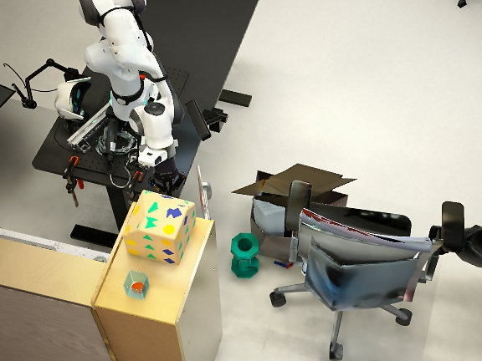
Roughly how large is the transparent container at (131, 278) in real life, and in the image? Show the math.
Real size ~ 8.7 cm
Opposite edges: (133, 298), (139, 271)
Apparent size = sqrt((139 - 133)**2 + (298 - 271)**2) = 28 px
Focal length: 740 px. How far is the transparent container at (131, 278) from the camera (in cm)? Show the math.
Distance from the camera = focal length * real size / apparent size = 740 * 8.7 / 28 = 229.9 cm
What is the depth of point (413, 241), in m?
2.500
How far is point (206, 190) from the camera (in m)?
2.615
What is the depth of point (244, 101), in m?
4.038
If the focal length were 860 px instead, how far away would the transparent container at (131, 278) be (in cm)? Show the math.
Distance from the camera = focal length * real size / apparent size = 860 * 8.7 / 28 = 267.2 cm
